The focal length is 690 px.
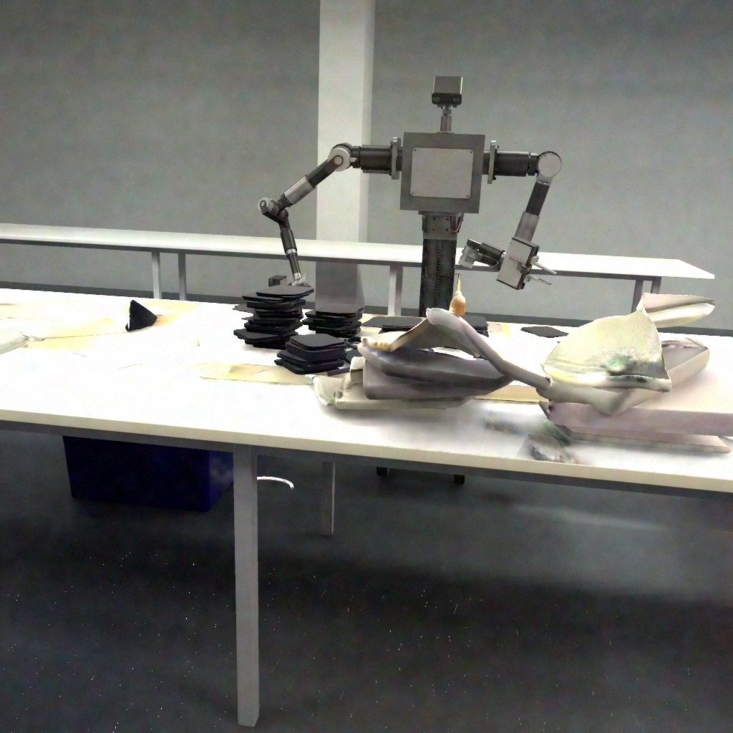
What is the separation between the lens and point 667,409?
48.21 inches

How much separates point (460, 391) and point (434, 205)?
1.465 m

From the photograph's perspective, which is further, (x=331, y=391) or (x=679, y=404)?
(x=331, y=391)

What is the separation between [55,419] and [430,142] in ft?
5.619

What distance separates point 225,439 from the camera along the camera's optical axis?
1.316 metres

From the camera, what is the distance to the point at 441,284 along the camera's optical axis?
2.947 m

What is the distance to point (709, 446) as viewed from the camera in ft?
4.180

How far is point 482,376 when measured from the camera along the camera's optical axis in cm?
123.3

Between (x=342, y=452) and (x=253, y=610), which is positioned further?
(x=253, y=610)

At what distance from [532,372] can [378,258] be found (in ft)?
9.542

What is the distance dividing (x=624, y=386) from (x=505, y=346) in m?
0.242

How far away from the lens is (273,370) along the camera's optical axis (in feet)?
5.522

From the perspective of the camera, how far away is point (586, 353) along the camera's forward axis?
131.6 centimetres

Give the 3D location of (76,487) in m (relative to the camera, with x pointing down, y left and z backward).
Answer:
(0.454, 1.089, -2.582)

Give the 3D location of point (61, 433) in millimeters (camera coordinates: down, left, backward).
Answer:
(141, 642, -1444)

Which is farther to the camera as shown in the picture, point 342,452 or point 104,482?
point 104,482

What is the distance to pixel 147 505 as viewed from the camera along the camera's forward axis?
8.392ft
